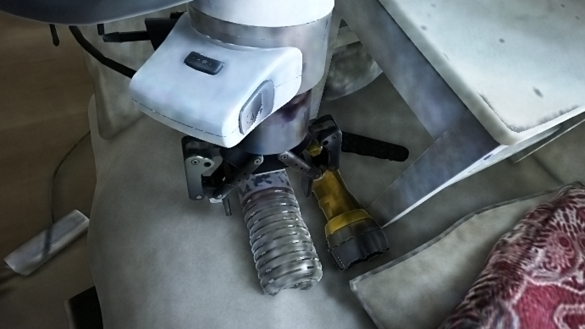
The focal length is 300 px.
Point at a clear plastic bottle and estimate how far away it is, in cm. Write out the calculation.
Pixel: (292, 242)
Edges: (250, 239), (305, 225)
Size in the image = √((305 − 250)² + (239 − 225)²) = 57 px
Real size ≈ 6.3 cm
Distance from the camera = focal length × real size ÷ size in the image = 300 × 6.3 ÷ 57 = 33.2 cm
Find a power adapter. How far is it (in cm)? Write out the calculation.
Pixel: (22, 260)
Edges: (40, 231), (55, 253)
Size in the image = √((55 − 40)² + (253 − 231)²) = 27 px
Real size ≈ 6.3 cm
Distance from the camera = focal length × real size ÷ size in the image = 300 × 6.3 ÷ 27 = 70.0 cm
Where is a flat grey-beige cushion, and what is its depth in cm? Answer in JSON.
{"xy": [414, 299], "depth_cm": 30.4}
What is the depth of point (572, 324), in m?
0.263
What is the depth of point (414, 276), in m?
0.319
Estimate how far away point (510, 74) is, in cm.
20.6
